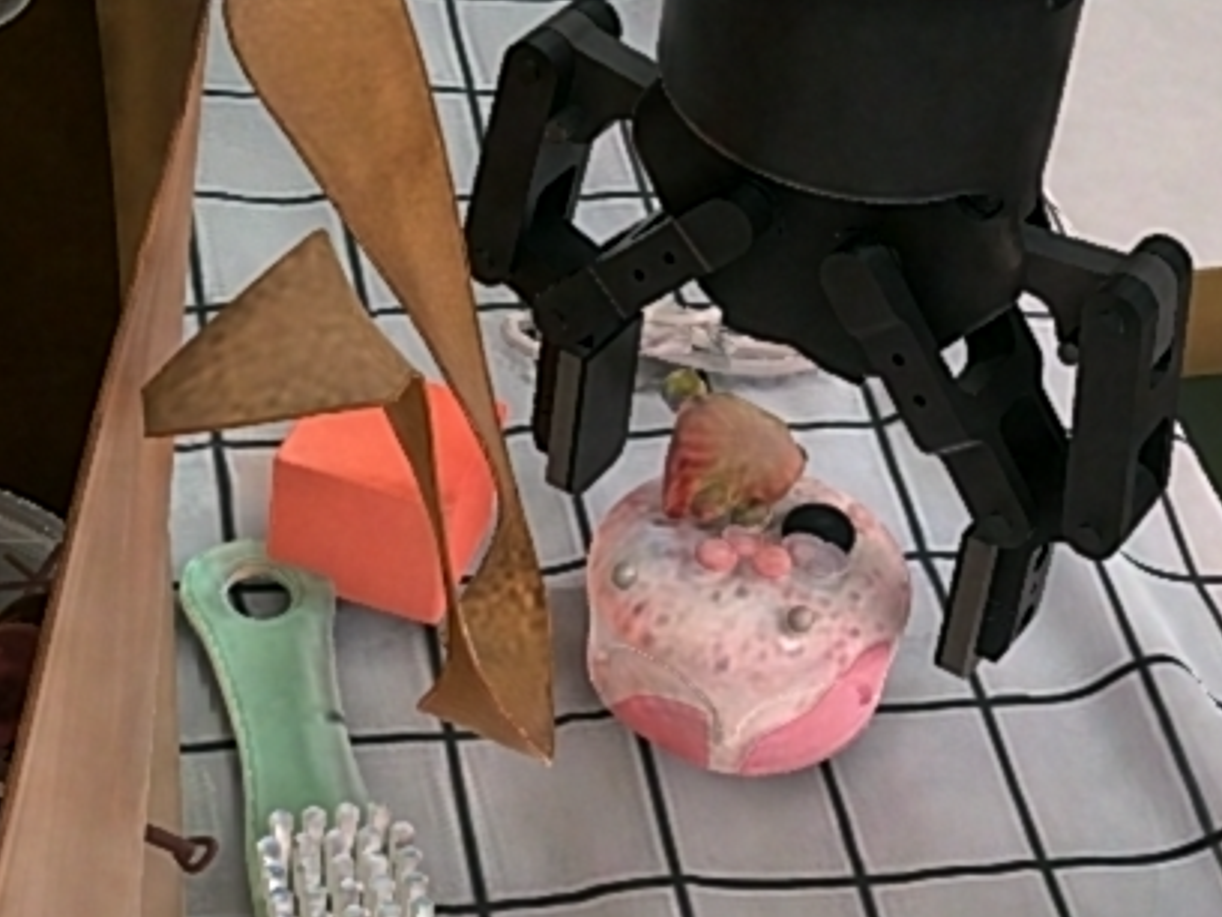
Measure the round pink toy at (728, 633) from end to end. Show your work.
True size ~ 6.8 cm
Endpoints: (674, 754), (808, 458)
Size in pixels = sqrt((808 - 674)**2 + (754 - 458)**2) = 325 px
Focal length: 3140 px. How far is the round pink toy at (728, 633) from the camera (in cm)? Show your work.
Depth = focal length * true size / size in pixels = 3140 * 6.8 / 325 = 65.7 cm
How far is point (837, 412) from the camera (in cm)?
74.8
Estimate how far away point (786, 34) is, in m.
0.535
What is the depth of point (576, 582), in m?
0.681
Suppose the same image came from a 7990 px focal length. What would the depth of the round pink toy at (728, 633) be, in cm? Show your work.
Depth = focal length * true size / size in pixels = 7990 * 6.8 / 325 = 167.2 cm
